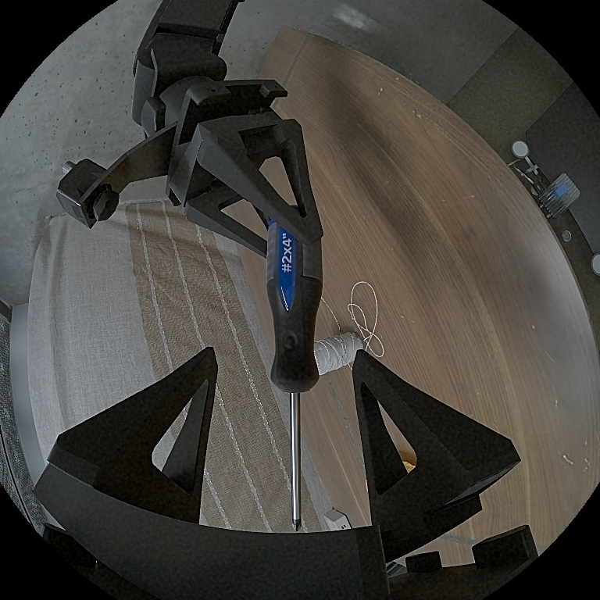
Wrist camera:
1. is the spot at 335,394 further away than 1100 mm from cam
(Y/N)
N
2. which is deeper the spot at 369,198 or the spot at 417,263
The spot at 369,198 is more distant.
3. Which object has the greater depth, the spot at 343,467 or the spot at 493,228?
Probably the spot at 343,467.
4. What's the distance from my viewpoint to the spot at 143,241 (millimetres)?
Around 720 mm.
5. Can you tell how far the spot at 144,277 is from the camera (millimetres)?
Somewhere near 676 mm.
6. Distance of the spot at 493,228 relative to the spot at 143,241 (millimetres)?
roughly 937 mm
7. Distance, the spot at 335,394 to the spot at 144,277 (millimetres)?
~674 mm
